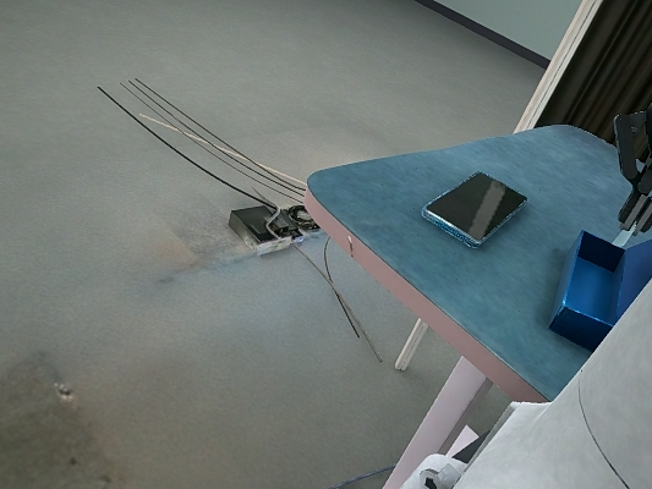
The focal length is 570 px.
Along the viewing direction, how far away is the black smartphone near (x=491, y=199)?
That's 0.672 meters.
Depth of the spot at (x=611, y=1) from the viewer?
Its depth is about 0.949 meters.
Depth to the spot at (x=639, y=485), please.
Around 0.197 meters.
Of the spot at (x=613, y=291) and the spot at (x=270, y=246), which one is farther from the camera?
The spot at (x=270, y=246), it's more distant.
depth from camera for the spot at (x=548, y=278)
0.585 meters.
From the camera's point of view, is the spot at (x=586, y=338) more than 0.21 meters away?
Yes.
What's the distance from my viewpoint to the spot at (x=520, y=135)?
Roughly 0.920 meters from the viewpoint.
